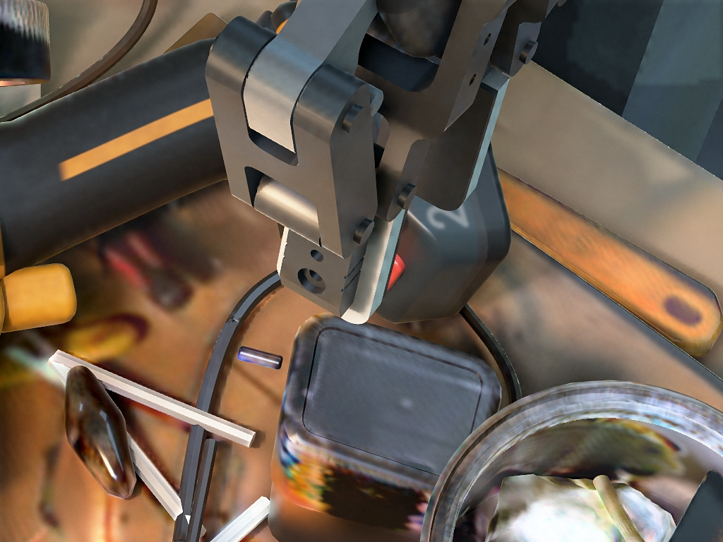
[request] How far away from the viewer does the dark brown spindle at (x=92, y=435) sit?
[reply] About 26.1 in
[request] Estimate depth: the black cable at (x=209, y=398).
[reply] About 26.9 in
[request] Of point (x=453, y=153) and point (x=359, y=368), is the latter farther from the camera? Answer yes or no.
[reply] Yes
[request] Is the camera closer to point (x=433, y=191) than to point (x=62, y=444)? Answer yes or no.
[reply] Yes
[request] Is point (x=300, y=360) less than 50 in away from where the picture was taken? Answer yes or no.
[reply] Yes
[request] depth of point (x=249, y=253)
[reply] About 28.3 in
